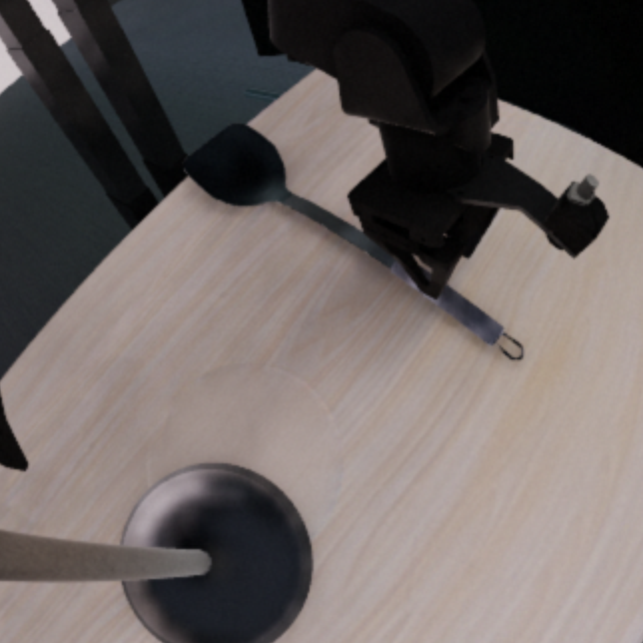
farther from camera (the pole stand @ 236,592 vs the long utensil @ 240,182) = The long utensil.
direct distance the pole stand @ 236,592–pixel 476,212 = 27.5 centimeters.
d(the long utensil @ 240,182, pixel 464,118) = 28.6 centimeters.
